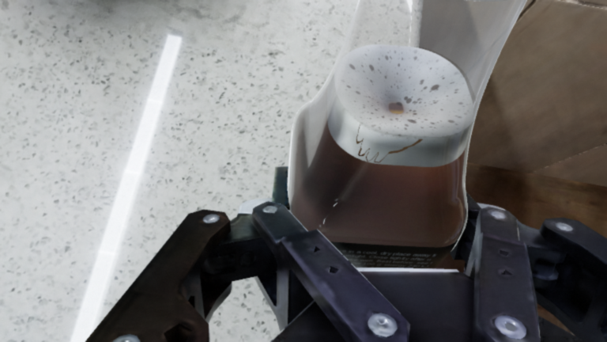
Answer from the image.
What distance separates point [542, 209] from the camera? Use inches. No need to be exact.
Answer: 47 inches.
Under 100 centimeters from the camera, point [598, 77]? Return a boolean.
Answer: True
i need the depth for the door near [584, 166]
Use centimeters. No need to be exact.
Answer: 100 centimeters.
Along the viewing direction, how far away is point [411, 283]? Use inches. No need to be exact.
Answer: 4 inches.
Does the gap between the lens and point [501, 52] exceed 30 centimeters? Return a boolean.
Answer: True
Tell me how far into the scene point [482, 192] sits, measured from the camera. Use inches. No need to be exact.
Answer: 47 inches.
